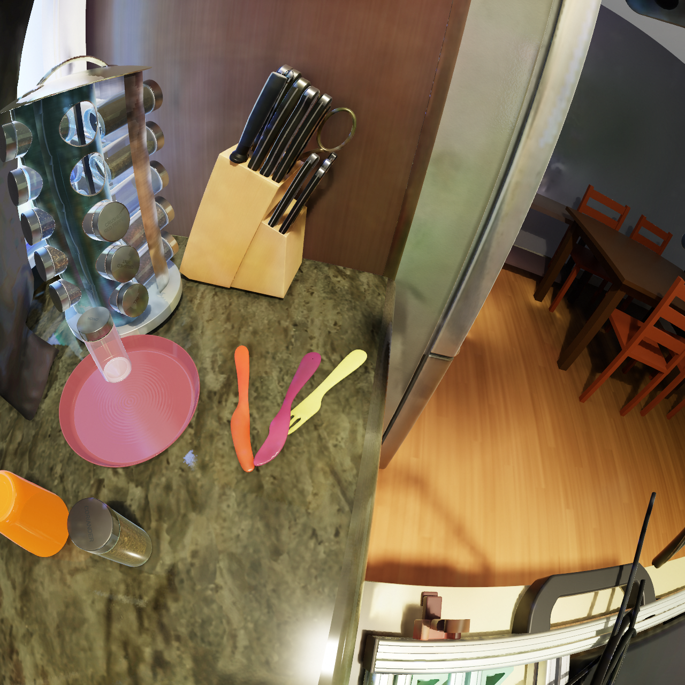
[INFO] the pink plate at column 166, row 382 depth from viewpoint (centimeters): 38
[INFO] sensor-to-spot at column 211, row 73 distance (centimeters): 38
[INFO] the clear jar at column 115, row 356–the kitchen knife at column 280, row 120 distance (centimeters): 33
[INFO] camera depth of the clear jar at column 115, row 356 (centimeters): 34
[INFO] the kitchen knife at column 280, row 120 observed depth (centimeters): 32
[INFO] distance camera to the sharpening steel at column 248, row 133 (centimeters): 34
